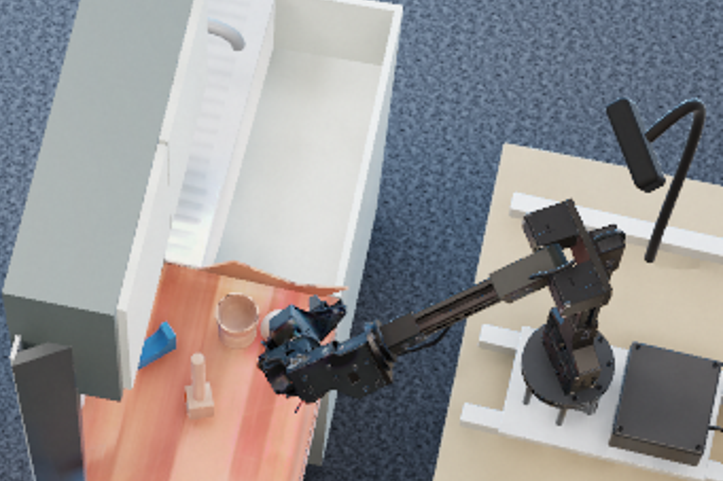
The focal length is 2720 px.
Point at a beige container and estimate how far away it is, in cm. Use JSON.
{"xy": [244, 318], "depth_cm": 285.4}
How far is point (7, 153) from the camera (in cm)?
357.3
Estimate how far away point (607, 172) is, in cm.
290.0
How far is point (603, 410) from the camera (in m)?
2.769
